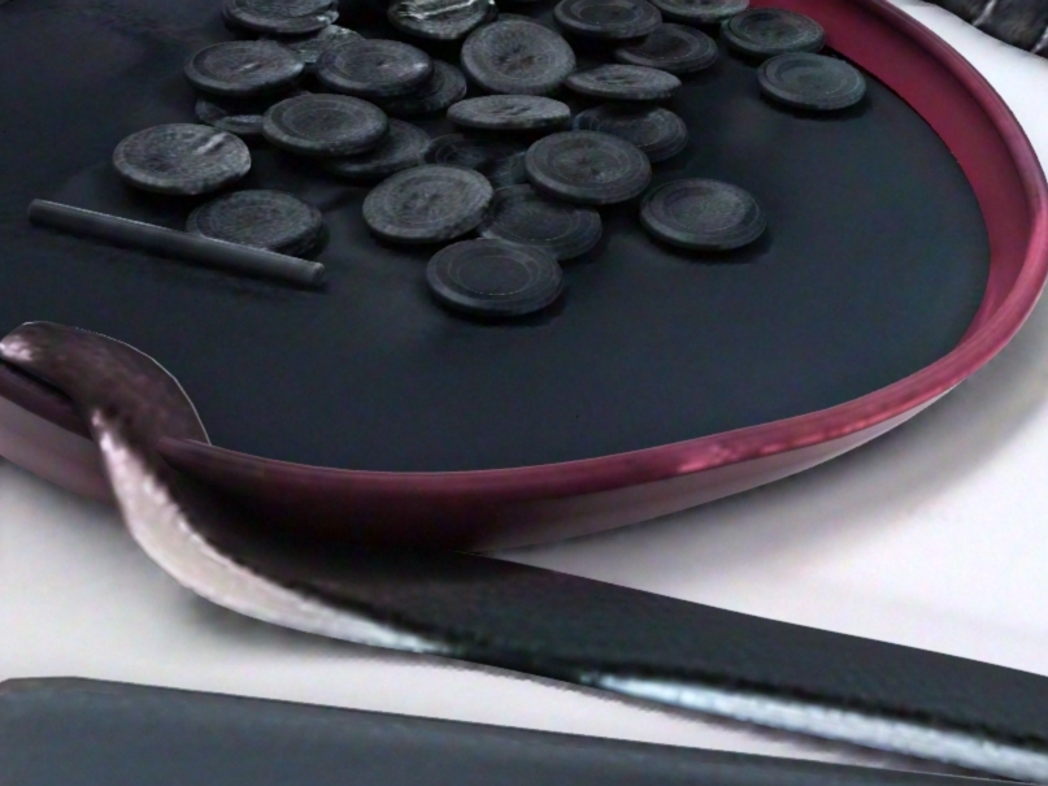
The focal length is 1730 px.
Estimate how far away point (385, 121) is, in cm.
34.3
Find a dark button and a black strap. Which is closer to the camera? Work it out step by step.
Dark button: at (509, 61), depth ≈ 37.3 cm
Black strap: at (475, 621), depth ≈ 24.3 cm
Comparison: 24.3 < 37.3
Answer: black strap
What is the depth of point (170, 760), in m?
0.211
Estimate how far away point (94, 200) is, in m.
0.323
